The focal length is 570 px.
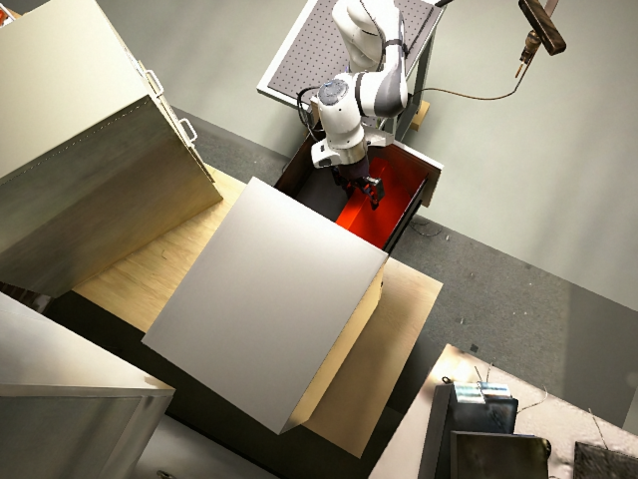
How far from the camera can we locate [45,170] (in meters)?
1.387

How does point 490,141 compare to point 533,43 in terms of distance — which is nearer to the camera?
point 533,43

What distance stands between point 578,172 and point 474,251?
70.1 cm

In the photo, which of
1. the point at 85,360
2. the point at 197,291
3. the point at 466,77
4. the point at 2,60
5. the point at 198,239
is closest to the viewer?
the point at 85,360

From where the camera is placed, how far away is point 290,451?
105.74 inches

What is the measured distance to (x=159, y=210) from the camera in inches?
74.44

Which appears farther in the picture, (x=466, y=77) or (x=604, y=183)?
(x=466, y=77)

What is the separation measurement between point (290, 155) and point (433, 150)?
76.8cm

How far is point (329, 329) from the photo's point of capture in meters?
1.265

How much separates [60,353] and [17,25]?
855mm

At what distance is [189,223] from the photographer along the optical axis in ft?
6.821

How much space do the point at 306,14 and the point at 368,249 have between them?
4.285ft

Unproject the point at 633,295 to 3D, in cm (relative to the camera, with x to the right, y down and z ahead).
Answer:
(153.3, 27.5, 275.8)

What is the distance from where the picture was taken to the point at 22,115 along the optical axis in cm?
136.1

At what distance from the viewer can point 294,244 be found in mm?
1322

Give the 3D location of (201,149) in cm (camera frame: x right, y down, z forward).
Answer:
(-64.7, -49.9, 312.8)

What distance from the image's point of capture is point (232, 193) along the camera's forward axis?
82.57 inches
